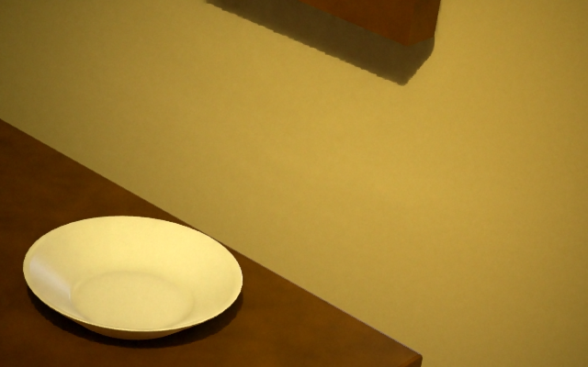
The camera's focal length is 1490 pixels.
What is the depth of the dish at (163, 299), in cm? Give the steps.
Physical size ≈ 17.5 cm
Edges: (25, 277), (242, 277)
Apparent size = 242 − 25 = 217 px
Distance = focal length × physical size ÷ apparent size = 1490 × 17.5 ÷ 217 = 120.2 cm
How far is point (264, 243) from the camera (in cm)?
138.3
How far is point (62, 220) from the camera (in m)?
1.331
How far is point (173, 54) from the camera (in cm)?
139.5
